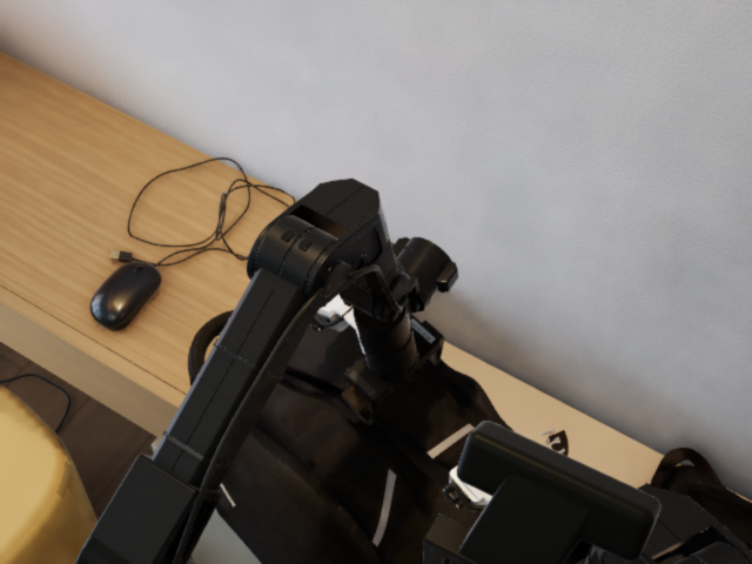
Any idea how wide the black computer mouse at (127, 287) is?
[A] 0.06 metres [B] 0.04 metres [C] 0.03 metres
A
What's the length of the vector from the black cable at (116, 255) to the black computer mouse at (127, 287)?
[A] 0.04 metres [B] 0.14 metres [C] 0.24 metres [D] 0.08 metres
D
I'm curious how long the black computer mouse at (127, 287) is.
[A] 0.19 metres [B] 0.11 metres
B
